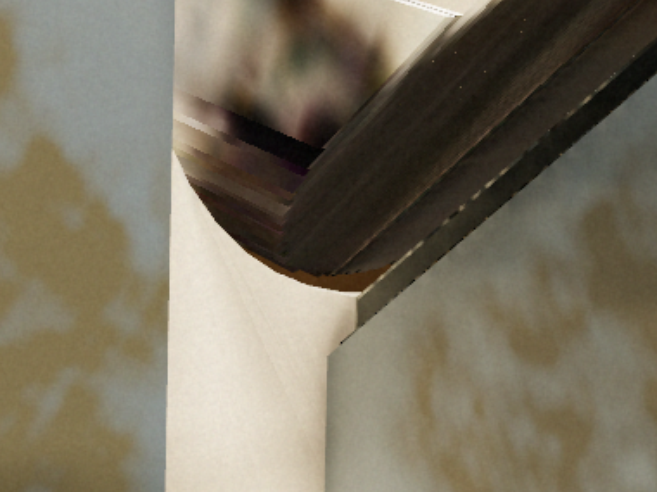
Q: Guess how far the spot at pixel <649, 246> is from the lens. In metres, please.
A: Roughly 0.196 metres
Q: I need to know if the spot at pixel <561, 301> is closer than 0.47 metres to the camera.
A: Yes
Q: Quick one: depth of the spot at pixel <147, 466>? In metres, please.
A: Roughly 0.232 metres
